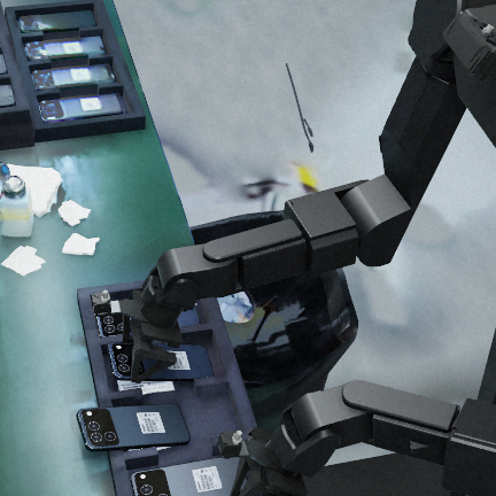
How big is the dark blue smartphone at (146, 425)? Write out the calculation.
Actual size ≈ 16.2 cm
Edge pixels: (80, 430), (185, 423)
Apparent size = √((185 - 80)² + (430 - 423)²) = 105 px
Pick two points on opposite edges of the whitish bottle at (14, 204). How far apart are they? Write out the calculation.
Actual size ≈ 10.9 cm
Edge pixels: (12, 175), (18, 236)
Apparent size = √((18 - 12)² + (236 - 175)²) = 61 px
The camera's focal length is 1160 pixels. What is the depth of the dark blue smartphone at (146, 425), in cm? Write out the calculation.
Depth = focal length · actual size / apparent size = 1160 · 16.2 / 105 = 179.0 cm
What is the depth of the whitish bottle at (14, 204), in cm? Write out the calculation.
Depth = focal length · actual size / apparent size = 1160 · 10.9 / 61 = 207.3 cm
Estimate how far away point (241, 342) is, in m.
2.333
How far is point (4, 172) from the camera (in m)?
1.990
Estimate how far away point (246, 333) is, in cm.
235.2
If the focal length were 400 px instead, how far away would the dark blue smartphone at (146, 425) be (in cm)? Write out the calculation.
Depth = focal length · actual size / apparent size = 400 · 16.2 / 105 = 61.7 cm
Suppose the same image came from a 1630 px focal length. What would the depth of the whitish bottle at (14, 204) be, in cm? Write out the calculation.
Depth = focal length · actual size / apparent size = 1630 · 10.9 / 61 = 291.3 cm
